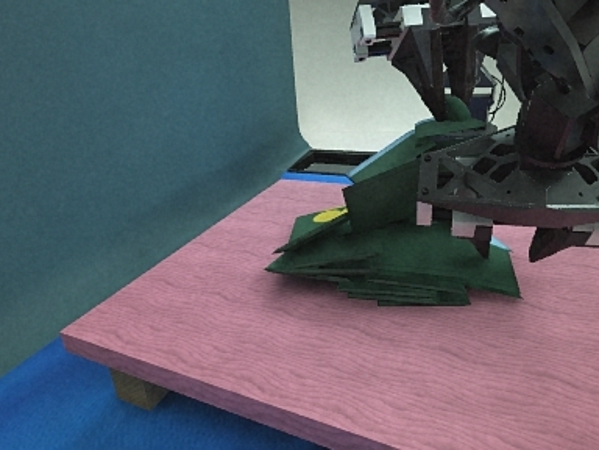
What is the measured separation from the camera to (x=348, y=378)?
0.291m

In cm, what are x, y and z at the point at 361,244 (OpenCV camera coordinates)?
(5.4, 1.7, 39.3)

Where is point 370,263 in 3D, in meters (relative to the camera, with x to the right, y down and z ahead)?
(0.058, 0.032, 0.366)

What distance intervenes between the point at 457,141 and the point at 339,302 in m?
0.165

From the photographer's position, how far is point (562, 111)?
0.237 m

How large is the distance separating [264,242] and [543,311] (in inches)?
10.52

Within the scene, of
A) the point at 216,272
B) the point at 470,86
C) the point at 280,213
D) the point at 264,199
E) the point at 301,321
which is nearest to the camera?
the point at 301,321

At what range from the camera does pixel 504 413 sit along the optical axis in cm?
26.1

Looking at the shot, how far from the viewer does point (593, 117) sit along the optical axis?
9.47 inches

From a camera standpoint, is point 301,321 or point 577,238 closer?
point 577,238

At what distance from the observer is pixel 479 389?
278 millimetres

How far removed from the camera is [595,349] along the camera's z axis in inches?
12.06

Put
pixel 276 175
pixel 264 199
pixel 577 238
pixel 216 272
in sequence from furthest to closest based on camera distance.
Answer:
pixel 276 175, pixel 264 199, pixel 216 272, pixel 577 238

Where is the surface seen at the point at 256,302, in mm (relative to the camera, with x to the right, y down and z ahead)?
(-37, 67, 378)

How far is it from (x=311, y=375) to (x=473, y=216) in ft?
0.518

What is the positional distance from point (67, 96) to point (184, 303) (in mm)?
329

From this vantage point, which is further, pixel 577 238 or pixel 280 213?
pixel 280 213

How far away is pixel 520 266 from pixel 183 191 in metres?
0.531

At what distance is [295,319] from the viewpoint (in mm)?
353

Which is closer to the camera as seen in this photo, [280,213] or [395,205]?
[395,205]

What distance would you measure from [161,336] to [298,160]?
0.757 meters

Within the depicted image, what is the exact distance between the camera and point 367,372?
295mm

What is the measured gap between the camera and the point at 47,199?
1.698 ft
